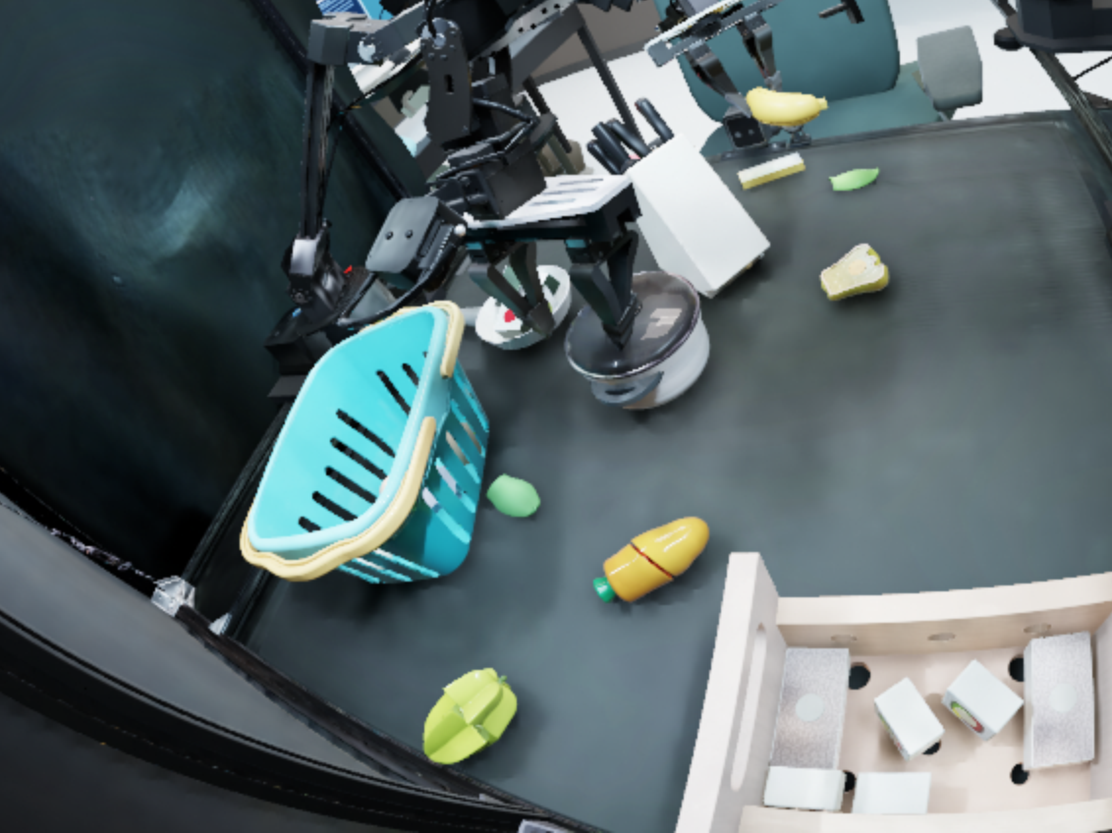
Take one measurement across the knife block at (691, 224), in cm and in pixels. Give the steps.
Real span ≈ 14.0 cm
Endpoints: (640, 159), (734, 280)
Span in the image = √((734 - 640)² + (280 - 159)²) = 153 px
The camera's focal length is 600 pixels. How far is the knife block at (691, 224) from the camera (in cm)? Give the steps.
Depth = focal length × real span / span in the image = 600 × 14.0 / 153 = 54.9 cm
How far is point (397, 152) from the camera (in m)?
1.091
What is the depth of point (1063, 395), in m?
0.326
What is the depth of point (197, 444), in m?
0.717
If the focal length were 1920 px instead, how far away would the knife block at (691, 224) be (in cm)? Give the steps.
Depth = focal length × real span / span in the image = 1920 × 14.0 / 153 = 175.7 cm
